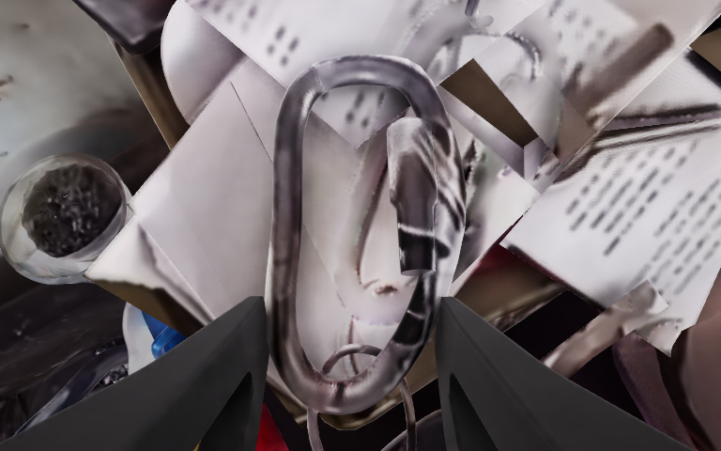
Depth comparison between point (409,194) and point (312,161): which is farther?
point (312,161)
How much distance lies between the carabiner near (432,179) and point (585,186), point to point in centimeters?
4.2
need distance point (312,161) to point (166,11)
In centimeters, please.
6.6
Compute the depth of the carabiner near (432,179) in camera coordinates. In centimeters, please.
9.2
